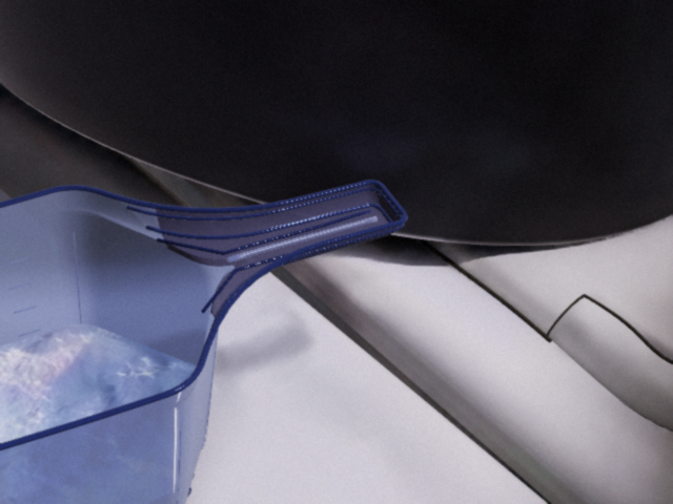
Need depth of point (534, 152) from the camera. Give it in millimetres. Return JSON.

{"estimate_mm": 362}

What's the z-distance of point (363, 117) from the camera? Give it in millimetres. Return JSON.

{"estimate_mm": 361}

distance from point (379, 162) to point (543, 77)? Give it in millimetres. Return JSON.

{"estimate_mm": 53}

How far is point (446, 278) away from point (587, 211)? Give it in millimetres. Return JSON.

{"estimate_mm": 44}

